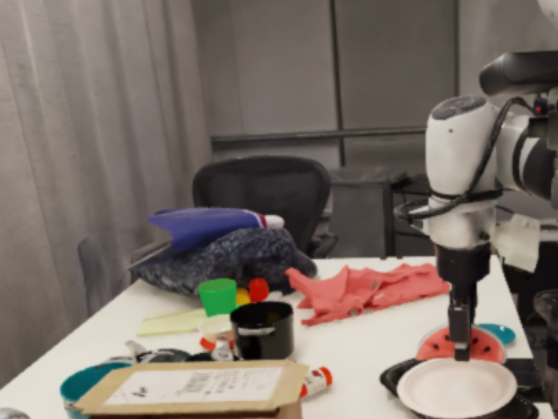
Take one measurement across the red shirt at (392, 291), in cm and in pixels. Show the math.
True size ≈ 31.5 cm
Edge pixels: (306, 296), (447, 289)
Apparent size = √((447 − 306)² + (296 − 289)²) = 141 px
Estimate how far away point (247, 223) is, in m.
1.410
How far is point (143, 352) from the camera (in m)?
1.136
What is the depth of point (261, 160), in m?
2.380
